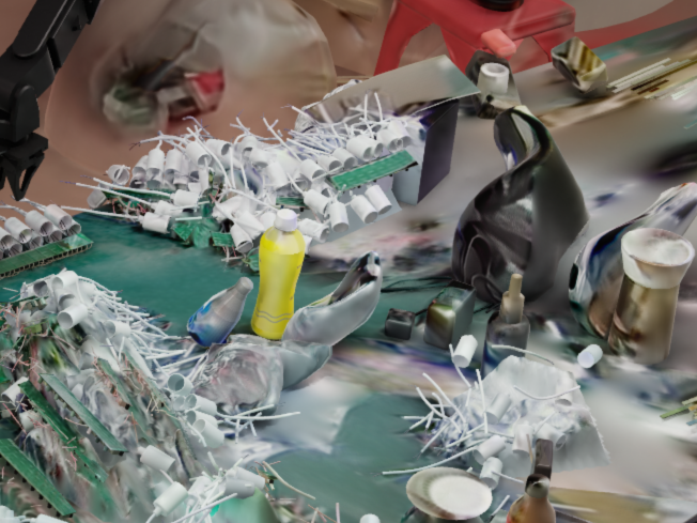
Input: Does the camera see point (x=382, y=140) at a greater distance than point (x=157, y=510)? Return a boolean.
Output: true
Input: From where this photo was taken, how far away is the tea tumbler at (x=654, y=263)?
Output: 3.63 m
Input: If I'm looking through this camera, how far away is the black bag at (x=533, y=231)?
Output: 3.85 m
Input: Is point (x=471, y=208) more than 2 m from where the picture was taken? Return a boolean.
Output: true
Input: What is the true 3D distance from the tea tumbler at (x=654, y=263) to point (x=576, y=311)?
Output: 0.22 m
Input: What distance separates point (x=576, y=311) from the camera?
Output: 3.80 m
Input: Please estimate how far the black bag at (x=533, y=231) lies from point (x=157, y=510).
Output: 0.93 m
